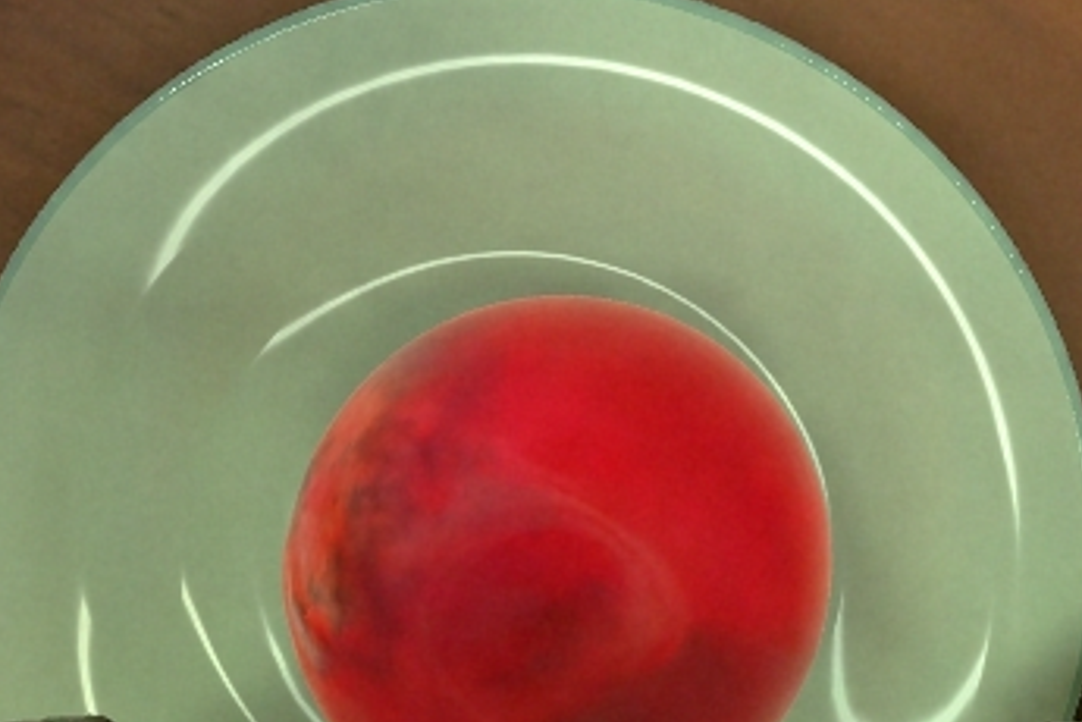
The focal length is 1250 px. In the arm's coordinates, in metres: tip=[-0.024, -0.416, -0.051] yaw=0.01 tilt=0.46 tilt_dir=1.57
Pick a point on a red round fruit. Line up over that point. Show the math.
Red round fruit: at (644, 550)
Spot straight below the gripper: (572, 595)
Offset right in the picture ≈ 0.008 m
Offset up in the picture ≈ 0.006 m
Picture right, in the arm's axes = (cos(yaw), sin(yaw)) = (cos(0.01), sin(0.01)) = (1.000, 0.010)
Picture up, in the arm's axes = (-sin(yaw), cos(yaw)) = (-0.010, 1.000)
Move = offset right × picture right + offset up × picture up = 0.008 × (1.000, 0.010) + 0.006 × (-0.010, 1.000) = (0.008, 0.006) m
Goal = tip + move = (-0.024, -0.416) + (0.008, 0.006) = (-0.016, -0.410) m
Distance to move = √(0.008² + 0.006²) = 0.010 m
Lined up before moving (within 0.02 m)? 0.010 < 0.02, so yes
